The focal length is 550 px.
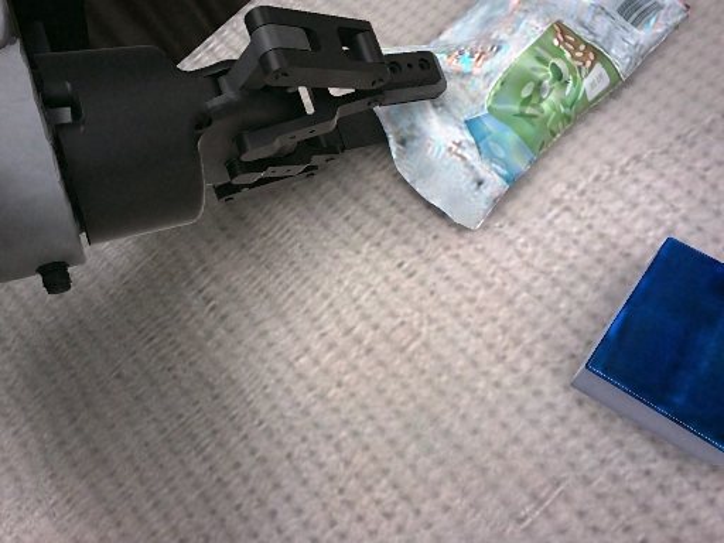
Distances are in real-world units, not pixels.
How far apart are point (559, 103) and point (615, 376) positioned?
148 millimetres

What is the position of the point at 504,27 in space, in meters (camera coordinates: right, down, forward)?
(0.075, -0.128, 0.289)

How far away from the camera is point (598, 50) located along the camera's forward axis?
28.8 centimetres

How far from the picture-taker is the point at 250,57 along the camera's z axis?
0.653 ft

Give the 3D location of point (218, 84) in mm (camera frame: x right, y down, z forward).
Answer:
(-56, -73, 213)

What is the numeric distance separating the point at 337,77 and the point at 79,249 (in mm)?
116

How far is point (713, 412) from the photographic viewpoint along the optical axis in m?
0.195

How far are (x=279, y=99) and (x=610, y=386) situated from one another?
0.568 feet

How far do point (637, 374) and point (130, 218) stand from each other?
7.88 inches

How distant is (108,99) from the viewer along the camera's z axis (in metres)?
0.194

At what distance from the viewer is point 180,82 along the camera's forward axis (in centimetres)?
20.6

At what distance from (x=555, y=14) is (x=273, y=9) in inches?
6.71

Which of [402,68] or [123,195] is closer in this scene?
[123,195]

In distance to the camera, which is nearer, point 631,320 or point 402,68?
point 631,320

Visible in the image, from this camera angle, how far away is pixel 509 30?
0.287 meters

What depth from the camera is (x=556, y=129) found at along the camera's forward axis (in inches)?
11.47

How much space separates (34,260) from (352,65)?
0.137 meters

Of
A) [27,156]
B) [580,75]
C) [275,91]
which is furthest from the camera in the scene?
[580,75]

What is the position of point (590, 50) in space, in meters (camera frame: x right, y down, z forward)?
(0.119, -0.115, 0.287)

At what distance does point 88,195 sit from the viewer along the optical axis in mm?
196

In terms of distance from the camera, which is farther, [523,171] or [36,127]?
[523,171]

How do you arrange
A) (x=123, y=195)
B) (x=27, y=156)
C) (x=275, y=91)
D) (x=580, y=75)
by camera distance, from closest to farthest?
(x=27, y=156) < (x=123, y=195) < (x=275, y=91) < (x=580, y=75)

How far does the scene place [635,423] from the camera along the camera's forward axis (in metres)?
0.246
